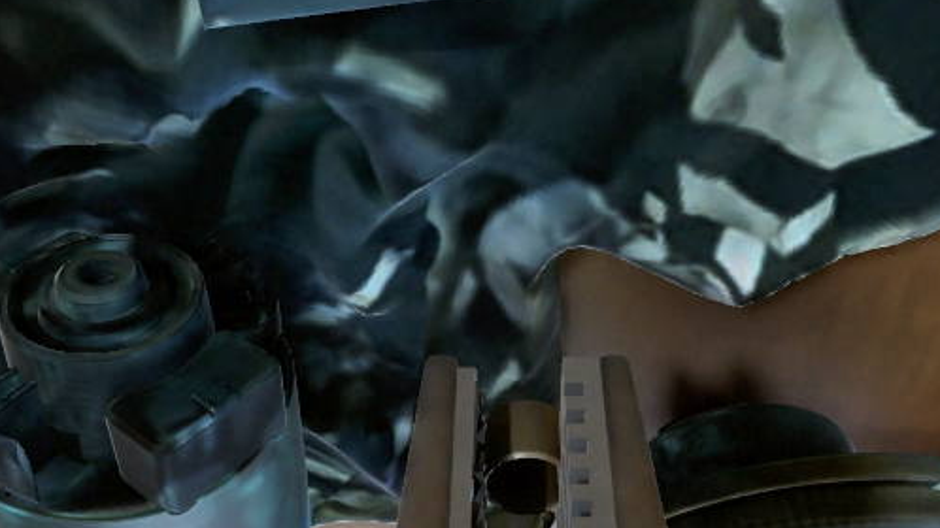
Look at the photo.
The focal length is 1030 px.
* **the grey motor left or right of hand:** Left
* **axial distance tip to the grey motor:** 35 millimeters
